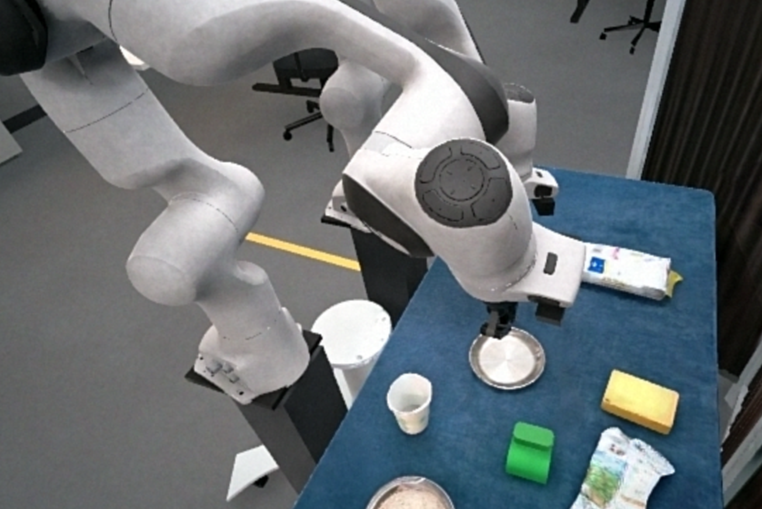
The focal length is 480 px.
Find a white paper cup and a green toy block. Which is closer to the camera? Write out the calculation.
White paper cup: pixel (414, 396), depth ≈ 83.6 cm
Green toy block: pixel (521, 463), depth ≈ 73.5 cm
Compare the depths: 73.5 < 83.6
Answer: green toy block
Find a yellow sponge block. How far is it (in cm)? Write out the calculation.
Location: (640, 409)
Opposite edges: (633, 422), (648, 382)
Apparent span = √((648 − 633)² + (422 − 382)²) = 43 px
True span ≈ 7.3 cm
Depth = focal length × true span ÷ apparent span = 480 × 7.3 ÷ 43 = 81.5 cm
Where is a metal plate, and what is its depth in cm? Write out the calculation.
Location: (500, 360)
Opposite edges: (471, 369), (543, 350)
Apparent span = √((543 − 471)² + (369 − 350)²) = 74 px
True span ≈ 13.9 cm
Depth = focal length × true span ÷ apparent span = 480 × 13.9 ÷ 74 = 90.2 cm
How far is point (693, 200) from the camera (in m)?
1.205
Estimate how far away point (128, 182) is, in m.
0.601
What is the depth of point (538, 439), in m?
0.736
